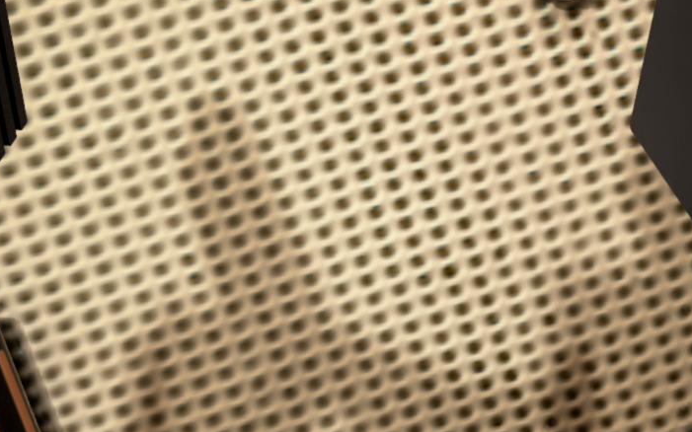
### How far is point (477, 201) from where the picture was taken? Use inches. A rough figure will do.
7 inches

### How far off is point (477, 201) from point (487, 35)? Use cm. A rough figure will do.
3 centimeters

